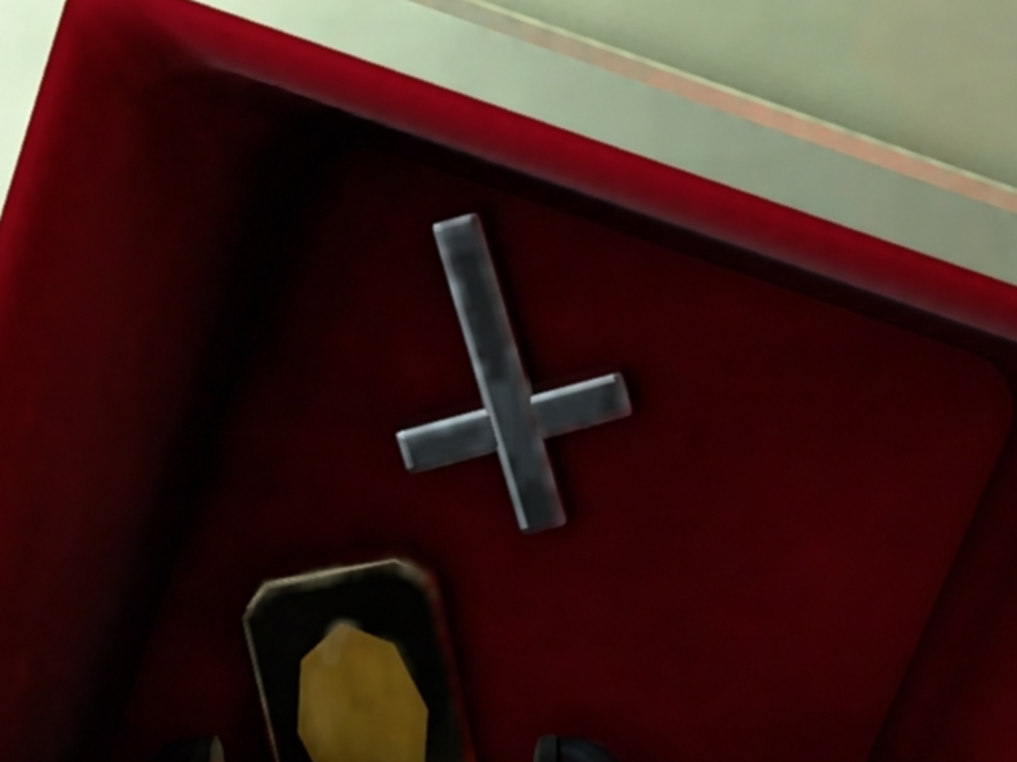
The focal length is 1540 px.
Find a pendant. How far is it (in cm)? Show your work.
Pixel: (385, 715)
Opposite edges: (270, 747), (465, 707)
Apparent size = sqrt((465 - 270)^2 + (747 - 707)^2) = 199 px
Actual size ≈ 1.2 cm
Distance = focal length * actual size / apparent size = 1540 * 1.2 / 199 = 9.3 cm
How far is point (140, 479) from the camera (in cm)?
8.4
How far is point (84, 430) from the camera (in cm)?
6.8
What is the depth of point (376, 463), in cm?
9.4
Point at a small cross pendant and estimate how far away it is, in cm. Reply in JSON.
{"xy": [504, 404], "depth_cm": 9.0}
